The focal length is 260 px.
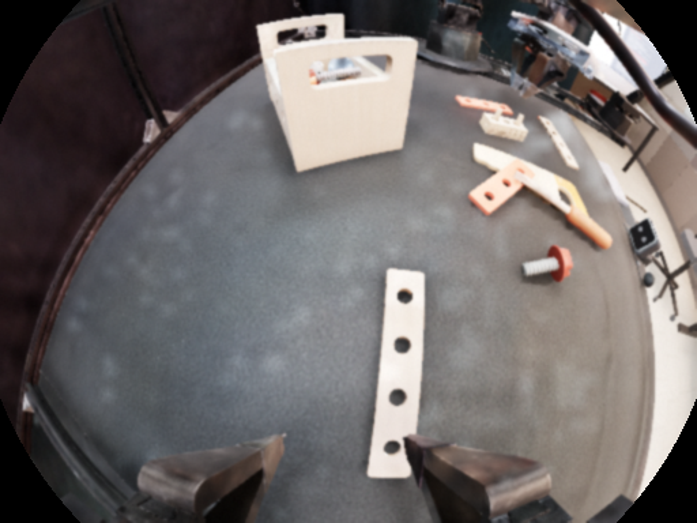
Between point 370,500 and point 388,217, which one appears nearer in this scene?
point 370,500

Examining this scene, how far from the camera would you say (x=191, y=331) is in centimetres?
17.4

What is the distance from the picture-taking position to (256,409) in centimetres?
15.0

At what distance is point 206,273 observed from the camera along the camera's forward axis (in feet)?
0.652

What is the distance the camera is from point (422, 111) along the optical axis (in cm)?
32.1

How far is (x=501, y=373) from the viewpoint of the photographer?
0.158 meters

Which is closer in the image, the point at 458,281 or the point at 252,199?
the point at 458,281

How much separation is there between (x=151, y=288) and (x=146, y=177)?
18.6 centimetres

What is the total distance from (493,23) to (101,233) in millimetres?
999

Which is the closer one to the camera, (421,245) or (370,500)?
(370,500)

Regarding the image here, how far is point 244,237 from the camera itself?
0.215m

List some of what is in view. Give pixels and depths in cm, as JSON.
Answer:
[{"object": "red headed screw", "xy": [557, 264], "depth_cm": 17.8}, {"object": "wooden toolbox", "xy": [366, 128], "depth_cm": 23.3}, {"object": "perforated block", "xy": [493, 189], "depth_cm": 23.3}]

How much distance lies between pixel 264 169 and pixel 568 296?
340mm

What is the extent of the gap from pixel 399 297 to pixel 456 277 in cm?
5.2

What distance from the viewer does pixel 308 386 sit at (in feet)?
0.521

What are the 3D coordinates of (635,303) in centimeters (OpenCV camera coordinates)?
(35.9, 5.2, 17.5)

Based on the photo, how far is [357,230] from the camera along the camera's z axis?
21.8 centimetres

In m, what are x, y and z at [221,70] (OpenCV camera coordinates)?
(-0.256, -0.385, 0.374)
